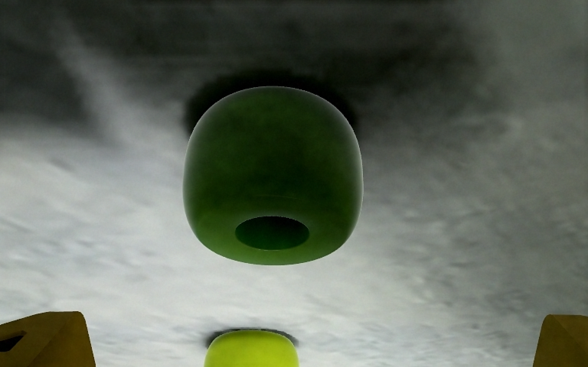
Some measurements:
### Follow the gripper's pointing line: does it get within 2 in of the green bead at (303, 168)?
yep

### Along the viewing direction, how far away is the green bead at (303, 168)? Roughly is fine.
about 4 in

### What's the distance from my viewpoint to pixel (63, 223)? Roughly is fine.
about 6 in

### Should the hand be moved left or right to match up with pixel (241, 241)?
left

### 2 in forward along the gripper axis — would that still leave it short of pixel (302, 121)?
nope

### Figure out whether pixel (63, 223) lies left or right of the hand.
left

